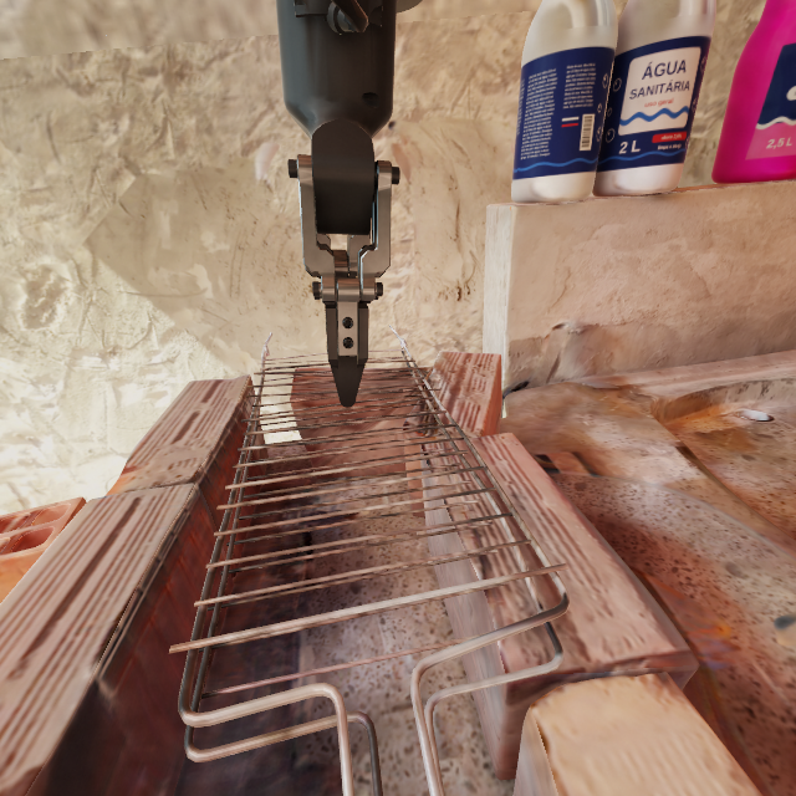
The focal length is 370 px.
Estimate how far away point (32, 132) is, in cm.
85.3
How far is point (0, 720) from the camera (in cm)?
15.5
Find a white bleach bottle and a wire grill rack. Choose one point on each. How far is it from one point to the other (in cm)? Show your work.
White bleach bottle: pixel (561, 61), depth: about 42.2 cm
Wire grill rack: pixel (460, 647), depth: about 14.3 cm
Gap across the image: about 50.7 cm
Depth gap = 42.2 - 14.3 = 27.9 cm
Total distance = sqrt(gap across the image^2 + depth gap^2) = sqrt(50.7^2 + 27.9^2) = 57.9 cm
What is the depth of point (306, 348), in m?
1.141
